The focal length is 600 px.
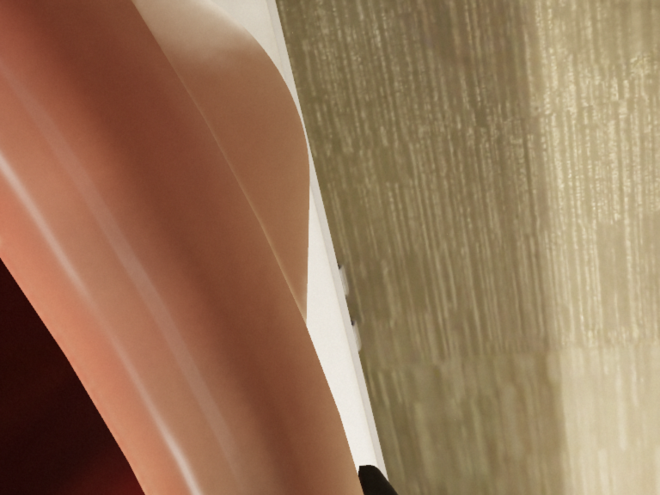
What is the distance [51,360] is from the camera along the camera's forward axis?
33.7cm

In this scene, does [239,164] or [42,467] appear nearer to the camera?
[239,164]

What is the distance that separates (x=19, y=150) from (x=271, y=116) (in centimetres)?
16.0

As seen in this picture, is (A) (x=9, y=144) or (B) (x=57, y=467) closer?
(A) (x=9, y=144)

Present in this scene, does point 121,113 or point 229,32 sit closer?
point 121,113

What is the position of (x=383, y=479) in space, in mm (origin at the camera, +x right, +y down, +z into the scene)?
(9, 37, 97)

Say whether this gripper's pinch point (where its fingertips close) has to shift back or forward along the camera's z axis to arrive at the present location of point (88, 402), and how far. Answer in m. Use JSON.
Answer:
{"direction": "forward", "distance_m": 0.210}

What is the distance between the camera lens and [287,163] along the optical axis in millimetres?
187

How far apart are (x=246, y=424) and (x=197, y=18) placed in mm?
143

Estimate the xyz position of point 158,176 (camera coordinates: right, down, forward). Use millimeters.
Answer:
(-11, -5, 40)

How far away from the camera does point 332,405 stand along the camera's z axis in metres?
0.06

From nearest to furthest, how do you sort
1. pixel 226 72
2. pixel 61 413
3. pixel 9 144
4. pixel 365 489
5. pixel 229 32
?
pixel 9 144 < pixel 365 489 < pixel 226 72 < pixel 229 32 < pixel 61 413

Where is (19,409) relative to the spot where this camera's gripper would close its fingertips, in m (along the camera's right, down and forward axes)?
(-0.154, 0.037, 0.199)

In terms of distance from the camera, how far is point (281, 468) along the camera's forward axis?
4.4 cm

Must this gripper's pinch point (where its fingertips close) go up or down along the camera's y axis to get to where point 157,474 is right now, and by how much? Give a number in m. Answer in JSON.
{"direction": "up", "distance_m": 0.029}

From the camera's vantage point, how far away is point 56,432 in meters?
0.30

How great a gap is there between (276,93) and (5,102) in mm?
209

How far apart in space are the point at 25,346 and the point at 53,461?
0.08 m

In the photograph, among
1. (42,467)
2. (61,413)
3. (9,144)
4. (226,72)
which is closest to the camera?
(9,144)

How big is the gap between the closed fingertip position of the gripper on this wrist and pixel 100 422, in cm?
23.1

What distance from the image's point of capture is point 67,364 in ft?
1.11

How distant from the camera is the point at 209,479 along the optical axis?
0.04 metres

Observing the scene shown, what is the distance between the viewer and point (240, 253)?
1.84 inches

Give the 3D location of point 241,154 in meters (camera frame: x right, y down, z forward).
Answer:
(-0.017, -0.018, 0.119)

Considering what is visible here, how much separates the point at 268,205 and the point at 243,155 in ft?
0.04

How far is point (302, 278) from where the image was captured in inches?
6.31

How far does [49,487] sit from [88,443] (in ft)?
0.09
